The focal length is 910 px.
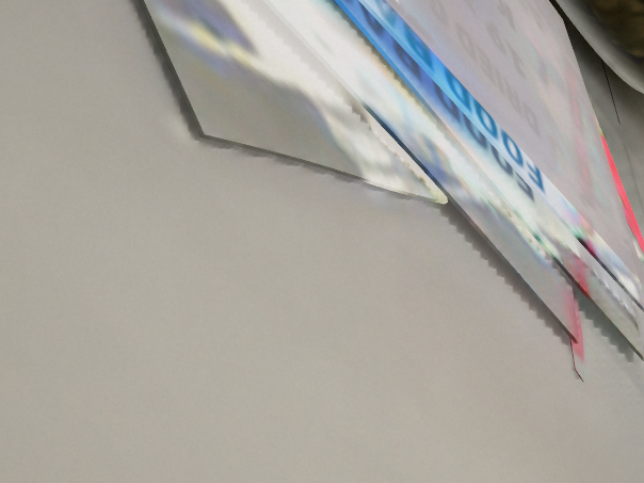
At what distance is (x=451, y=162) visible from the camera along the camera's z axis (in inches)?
10.19

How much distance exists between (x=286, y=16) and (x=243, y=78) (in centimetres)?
2.7

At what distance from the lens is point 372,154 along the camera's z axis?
22.5cm

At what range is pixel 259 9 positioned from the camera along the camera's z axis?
210 mm

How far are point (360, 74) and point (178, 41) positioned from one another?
0.067 m

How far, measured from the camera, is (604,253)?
328mm

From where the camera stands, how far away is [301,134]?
0.200 metres

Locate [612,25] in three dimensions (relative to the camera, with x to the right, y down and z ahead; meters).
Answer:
(0.145, -0.108, 0.452)

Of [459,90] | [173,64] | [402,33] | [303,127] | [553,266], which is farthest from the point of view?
[553,266]

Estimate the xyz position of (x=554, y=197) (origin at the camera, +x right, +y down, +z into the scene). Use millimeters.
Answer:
(78, -15, 306)

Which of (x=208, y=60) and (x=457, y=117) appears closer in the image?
(x=208, y=60)

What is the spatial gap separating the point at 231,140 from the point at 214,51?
0.84 inches

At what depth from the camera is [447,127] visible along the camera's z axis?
262 mm

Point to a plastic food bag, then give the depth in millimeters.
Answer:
[517,73], 317 millimeters

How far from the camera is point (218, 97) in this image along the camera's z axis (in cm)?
18.0

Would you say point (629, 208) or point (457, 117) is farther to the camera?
point (629, 208)

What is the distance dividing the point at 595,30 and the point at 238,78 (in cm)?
33.9

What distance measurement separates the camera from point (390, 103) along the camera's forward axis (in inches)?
9.43
